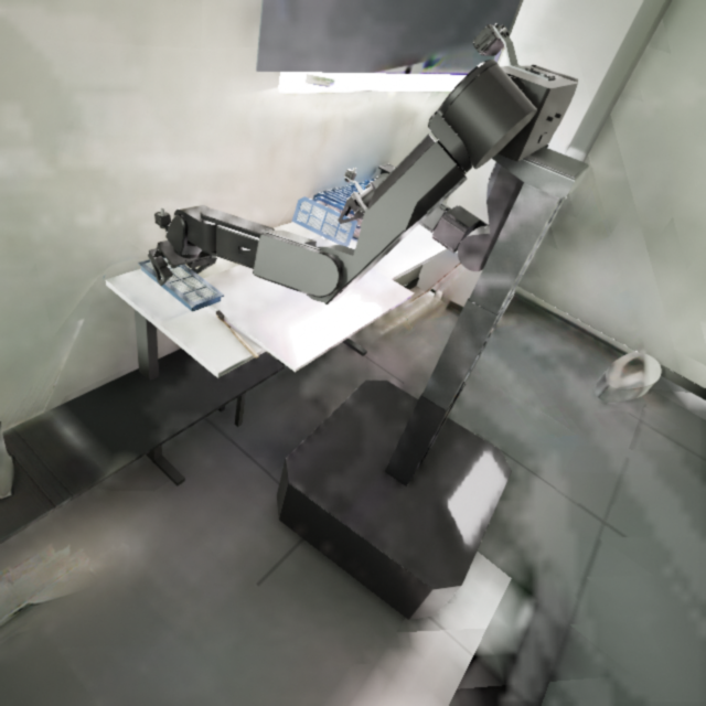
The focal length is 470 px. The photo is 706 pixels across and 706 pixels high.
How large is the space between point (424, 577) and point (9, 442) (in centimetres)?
107.1

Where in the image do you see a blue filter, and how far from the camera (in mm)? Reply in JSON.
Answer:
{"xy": [321, 223], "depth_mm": 1433}

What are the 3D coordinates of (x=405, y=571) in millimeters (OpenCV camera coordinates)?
(140, 585, 1253)

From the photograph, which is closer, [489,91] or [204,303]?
[489,91]

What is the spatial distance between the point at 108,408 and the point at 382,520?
2.634 feet

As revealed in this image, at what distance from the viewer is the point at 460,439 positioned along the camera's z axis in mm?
1652

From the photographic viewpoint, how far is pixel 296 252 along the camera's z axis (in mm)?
828

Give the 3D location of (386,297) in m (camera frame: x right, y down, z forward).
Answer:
(0.094, -0.156, 1.316)

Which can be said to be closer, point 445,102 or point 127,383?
point 445,102

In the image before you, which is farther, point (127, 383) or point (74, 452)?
point (127, 383)

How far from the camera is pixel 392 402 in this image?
67.44 inches

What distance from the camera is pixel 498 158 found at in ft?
2.88

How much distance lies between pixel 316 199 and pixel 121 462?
97.8cm

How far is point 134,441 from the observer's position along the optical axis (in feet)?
3.83

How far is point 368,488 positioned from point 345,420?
0.26 meters

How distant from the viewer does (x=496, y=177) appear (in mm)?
1119

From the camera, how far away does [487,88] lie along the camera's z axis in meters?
0.69

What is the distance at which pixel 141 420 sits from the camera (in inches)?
48.02
